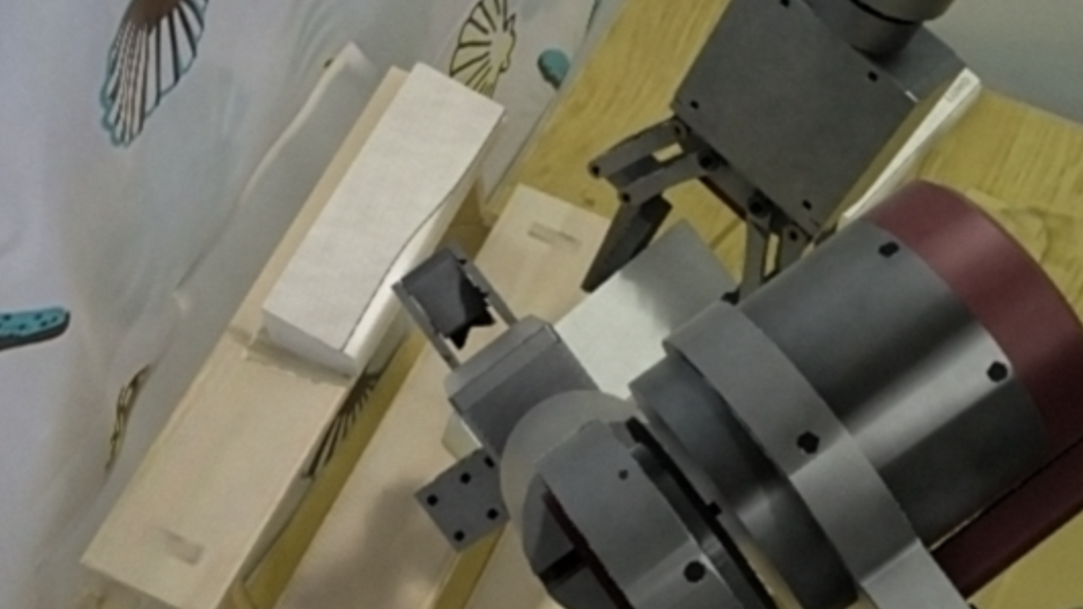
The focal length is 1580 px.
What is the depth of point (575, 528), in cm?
32.4
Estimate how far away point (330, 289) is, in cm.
74.0
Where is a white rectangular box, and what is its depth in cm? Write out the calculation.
Position in the image: (399, 162)
Edge pixels: (302, 355), (462, 83)
Size in pixels = √((462 − 302)² + (355 − 83)²) = 316 px
Actual size ≈ 16.3 cm
Depth = focal length × actual size / size in pixels = 1580 × 16.3 / 316 = 81.5 cm
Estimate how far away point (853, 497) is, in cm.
30.7
